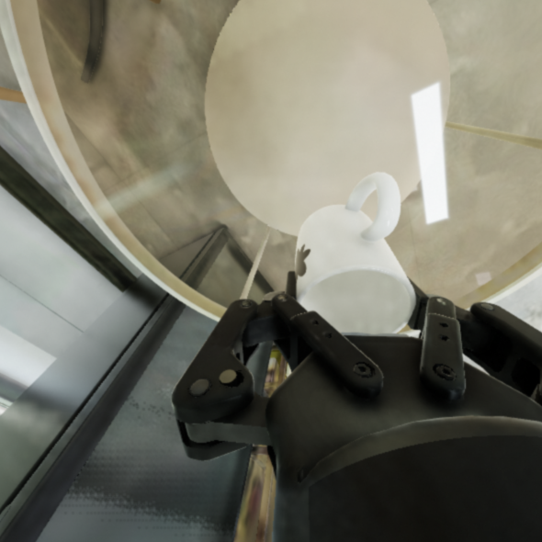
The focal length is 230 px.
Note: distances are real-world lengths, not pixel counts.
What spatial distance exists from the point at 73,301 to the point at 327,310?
94.3 centimetres

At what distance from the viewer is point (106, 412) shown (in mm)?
380

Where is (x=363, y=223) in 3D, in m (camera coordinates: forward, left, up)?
(0.147, -0.066, 0.033)

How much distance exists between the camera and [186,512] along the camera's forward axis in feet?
1.387

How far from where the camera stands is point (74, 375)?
0.513 meters

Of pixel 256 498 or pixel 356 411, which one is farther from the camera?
pixel 256 498

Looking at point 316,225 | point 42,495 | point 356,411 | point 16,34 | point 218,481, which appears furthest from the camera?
point 218,481

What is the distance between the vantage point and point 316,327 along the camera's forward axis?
0.089m

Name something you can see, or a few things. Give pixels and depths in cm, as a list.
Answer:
- white mug (377, 287): 16.7 cm

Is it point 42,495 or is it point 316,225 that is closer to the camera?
point 316,225

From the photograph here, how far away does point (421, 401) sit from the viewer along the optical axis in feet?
0.209

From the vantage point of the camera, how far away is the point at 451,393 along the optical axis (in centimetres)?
6.1

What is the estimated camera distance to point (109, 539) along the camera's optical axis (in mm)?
341

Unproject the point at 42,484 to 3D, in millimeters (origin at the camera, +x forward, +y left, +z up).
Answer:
(312, 259, -248)

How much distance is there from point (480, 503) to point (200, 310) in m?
0.405

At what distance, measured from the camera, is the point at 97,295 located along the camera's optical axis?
0.907 meters

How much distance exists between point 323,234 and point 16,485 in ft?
1.597

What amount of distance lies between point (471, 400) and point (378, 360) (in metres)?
0.027
